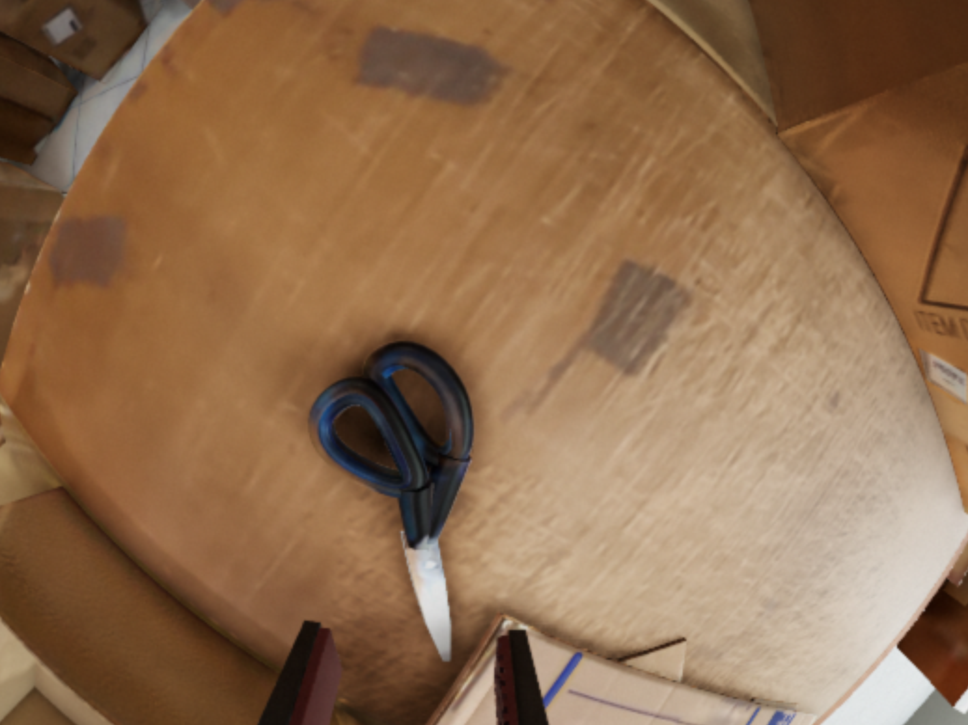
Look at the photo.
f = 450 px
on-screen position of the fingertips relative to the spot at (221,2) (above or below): Below
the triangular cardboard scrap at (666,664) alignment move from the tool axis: Right: 0.150 m and down: 0.154 m
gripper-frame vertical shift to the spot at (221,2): Up: 0.256 m
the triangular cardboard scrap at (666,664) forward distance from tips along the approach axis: 0.088 m
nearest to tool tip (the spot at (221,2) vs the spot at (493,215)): The spot at (493,215)
